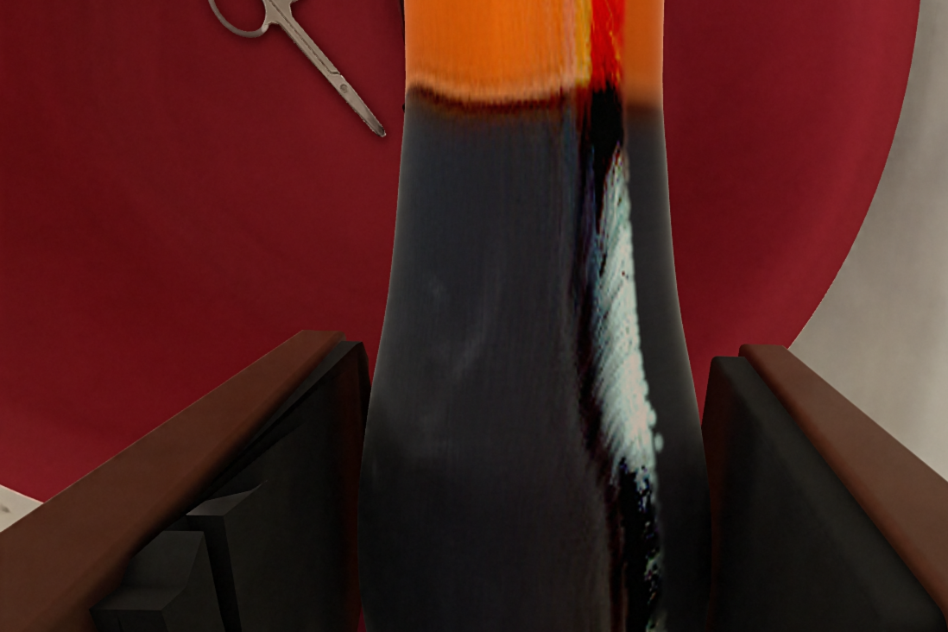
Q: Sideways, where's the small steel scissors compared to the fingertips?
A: 4.7 in left or so.
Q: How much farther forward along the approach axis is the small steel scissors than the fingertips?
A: It's 9.6 in.
